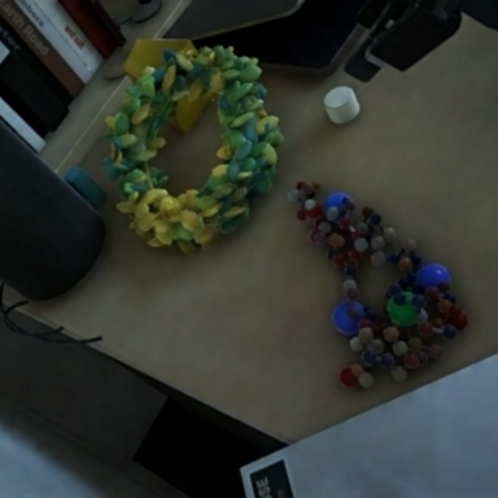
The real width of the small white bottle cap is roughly 2.6 cm.
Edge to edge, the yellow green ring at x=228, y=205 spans 16.0 cm.
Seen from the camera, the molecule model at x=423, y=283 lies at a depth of 38.4 cm.
